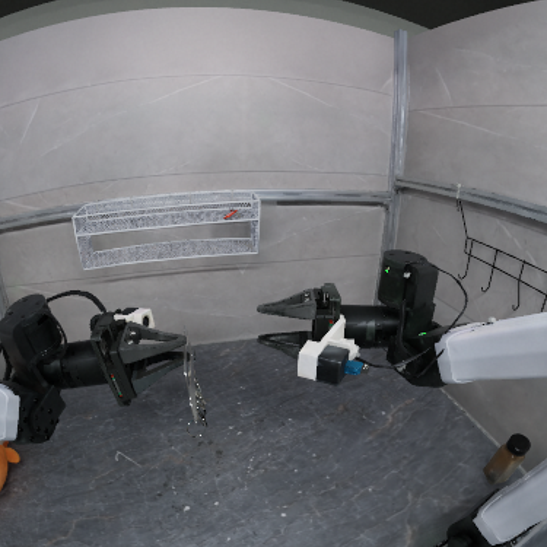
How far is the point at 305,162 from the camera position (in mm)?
817

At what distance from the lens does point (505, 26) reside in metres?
0.40

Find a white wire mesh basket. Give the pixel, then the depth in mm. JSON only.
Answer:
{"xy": [255, 238], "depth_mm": 760}

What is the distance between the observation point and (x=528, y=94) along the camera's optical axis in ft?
1.33

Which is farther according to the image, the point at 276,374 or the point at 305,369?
the point at 276,374

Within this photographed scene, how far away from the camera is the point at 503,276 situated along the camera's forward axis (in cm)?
54.5

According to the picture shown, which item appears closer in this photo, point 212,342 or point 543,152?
point 543,152

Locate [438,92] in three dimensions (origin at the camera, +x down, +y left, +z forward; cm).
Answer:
(-48.1, -42.0, 65.5)

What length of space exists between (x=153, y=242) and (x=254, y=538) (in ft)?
2.31

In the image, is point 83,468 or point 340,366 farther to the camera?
point 83,468

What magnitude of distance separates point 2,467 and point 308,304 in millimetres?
656

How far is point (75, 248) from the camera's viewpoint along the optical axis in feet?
2.41

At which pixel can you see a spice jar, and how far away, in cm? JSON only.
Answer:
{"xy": [517, 452], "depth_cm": 36.3}

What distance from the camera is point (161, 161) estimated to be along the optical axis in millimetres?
724

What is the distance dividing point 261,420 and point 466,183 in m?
0.71

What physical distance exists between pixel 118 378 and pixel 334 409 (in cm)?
48.7

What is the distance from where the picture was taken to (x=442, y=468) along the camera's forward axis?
0.46m

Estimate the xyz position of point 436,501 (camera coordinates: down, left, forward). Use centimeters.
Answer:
(39.4, -27.9, 39.5)

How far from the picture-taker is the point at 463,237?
65.7cm
